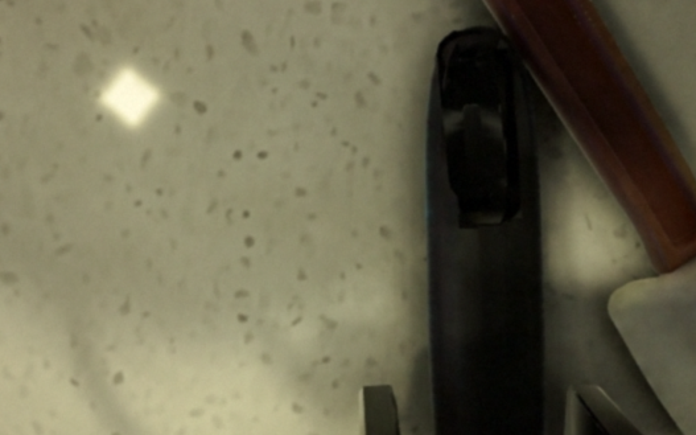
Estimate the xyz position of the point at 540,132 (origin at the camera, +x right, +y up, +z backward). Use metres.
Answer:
(0.047, 0.021, -0.176)

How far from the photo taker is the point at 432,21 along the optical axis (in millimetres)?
176

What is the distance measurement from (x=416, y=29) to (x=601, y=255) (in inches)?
2.81

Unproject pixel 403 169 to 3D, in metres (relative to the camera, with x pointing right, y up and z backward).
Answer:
(0.014, 0.012, -0.176)

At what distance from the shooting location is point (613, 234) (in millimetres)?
176

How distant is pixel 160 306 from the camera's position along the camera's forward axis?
17.6cm

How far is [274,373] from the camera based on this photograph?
6.93 inches

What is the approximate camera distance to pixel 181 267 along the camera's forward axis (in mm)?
176

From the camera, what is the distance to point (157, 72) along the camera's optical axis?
17.7cm

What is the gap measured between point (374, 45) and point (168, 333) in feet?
0.28

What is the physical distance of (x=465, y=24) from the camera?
0.578 ft

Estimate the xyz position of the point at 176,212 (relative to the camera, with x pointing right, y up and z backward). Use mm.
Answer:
(-41, 1, -176)

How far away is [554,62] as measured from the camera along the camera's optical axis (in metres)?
0.17

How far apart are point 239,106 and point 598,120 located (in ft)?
0.28

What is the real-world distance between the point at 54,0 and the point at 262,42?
0.05 m

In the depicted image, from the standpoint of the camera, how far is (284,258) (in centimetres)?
17.6
